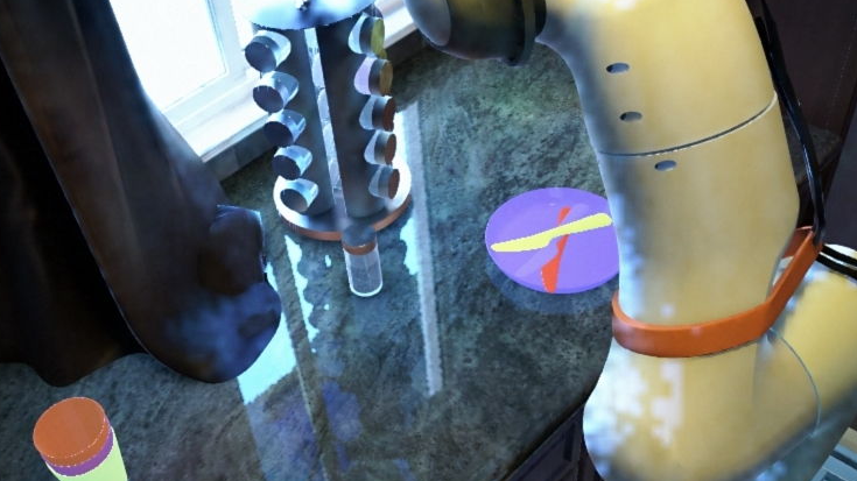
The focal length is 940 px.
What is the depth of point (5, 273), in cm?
114.5
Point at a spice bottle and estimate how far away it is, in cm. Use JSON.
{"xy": [364, 270], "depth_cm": 118.0}
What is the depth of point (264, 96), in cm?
114.2
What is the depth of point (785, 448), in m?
0.61
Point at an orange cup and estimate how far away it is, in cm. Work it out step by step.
Pixel: (69, 431)
Edges: (36, 449), (104, 415)
Size in the image = √((104 − 36)² + (449 − 415)²) = 76 px
Physical size ≈ 7.7 cm
Distance = focal length × physical size ÷ size in the image = 940 × 7.7 ÷ 76 = 95.2 cm
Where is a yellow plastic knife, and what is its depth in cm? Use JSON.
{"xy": [527, 243], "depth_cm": 119.1}
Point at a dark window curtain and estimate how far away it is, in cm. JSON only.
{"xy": [18, 221], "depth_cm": 108.6}
